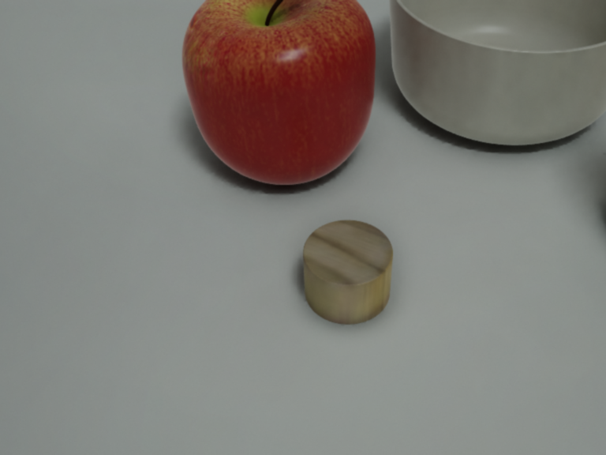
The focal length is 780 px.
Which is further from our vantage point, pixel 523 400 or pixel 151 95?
pixel 151 95

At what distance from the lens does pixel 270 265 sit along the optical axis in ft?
0.979

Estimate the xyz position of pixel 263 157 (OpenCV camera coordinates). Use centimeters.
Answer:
(-1.5, -2.7, 30.2)

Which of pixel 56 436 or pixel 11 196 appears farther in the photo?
pixel 11 196

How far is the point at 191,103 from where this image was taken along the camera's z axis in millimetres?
309

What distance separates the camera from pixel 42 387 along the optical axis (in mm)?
263

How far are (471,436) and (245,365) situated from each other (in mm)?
78

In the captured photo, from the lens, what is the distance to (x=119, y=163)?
343 mm

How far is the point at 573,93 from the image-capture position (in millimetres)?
311

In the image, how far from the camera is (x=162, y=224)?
1.035 ft

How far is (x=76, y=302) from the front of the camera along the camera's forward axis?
0.946 feet

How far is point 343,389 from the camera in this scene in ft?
0.847

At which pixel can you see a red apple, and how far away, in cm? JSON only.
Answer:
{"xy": [270, 122], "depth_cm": 28.9}

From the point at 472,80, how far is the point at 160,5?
20.4 cm

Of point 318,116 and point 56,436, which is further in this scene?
point 318,116

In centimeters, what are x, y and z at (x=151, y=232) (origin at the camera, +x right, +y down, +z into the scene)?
(-6.0, 0.2, 31.2)

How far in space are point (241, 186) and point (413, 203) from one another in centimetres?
7.2

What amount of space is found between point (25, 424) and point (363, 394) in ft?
0.357

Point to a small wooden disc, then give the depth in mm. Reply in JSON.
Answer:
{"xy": [364, 253], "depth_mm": 272}
